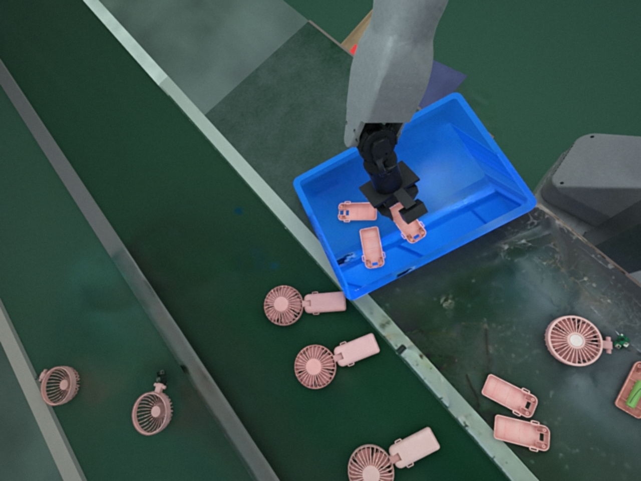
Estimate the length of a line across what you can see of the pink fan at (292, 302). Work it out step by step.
Physical size ≈ 17.3 cm
Opposite edges: (264, 310), (335, 292)
Apparent size = √((335 − 264)² + (310 − 292)²) = 73 px
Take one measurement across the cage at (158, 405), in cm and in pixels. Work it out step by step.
Physical size ≈ 8.2 cm
Opposite edges: (142, 394), (171, 415)
Apparent size = √((171 − 142)² + (415 − 394)²) = 36 px
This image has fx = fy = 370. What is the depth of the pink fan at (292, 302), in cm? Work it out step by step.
Depth = focal length × physical size / apparent size = 370 × 17.3 / 73 = 87.7 cm
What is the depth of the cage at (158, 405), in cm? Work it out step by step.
Depth = focal length × physical size / apparent size = 370 × 8.2 / 36 = 84.3 cm
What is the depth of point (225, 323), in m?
0.90
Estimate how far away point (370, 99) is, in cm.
54.9
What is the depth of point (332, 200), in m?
0.90
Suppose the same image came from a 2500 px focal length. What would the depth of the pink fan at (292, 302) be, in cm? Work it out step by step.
Depth = focal length × physical size / apparent size = 2500 × 17.3 / 73 = 592.5 cm
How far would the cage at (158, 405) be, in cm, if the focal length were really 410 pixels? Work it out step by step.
Depth = focal length × physical size / apparent size = 410 × 8.2 / 36 = 93.4 cm
